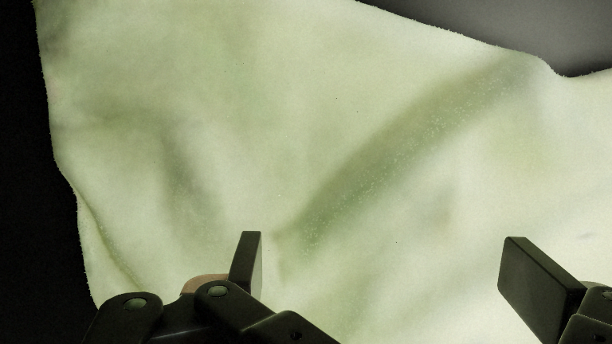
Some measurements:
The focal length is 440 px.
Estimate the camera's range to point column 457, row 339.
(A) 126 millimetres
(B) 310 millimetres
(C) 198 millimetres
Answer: C
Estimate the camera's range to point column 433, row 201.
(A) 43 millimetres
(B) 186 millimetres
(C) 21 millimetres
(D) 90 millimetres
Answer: B
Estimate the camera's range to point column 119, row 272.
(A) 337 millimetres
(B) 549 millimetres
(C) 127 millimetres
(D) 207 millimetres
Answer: D
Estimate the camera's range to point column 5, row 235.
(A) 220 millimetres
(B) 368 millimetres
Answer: A
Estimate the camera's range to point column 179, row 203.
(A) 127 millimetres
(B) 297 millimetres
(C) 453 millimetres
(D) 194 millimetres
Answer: D
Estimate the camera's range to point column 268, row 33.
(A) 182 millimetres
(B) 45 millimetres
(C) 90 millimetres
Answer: A
